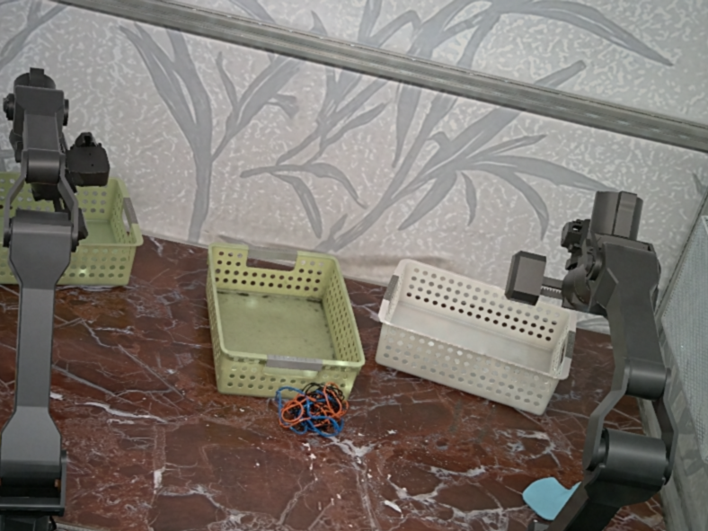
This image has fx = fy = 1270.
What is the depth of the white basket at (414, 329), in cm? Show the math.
True size ~ 29.7 cm
Opposite edges: (381, 306), (569, 367)
Apparent size = sqrt((569 - 381)**2 + (367 - 306)**2) = 198 px
Distance from the camera = focal length * true size / apparent size = 1270 * 29.7 / 198 = 190.5 cm
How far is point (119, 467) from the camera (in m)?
1.648
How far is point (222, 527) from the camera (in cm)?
159.8
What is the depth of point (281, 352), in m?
1.926
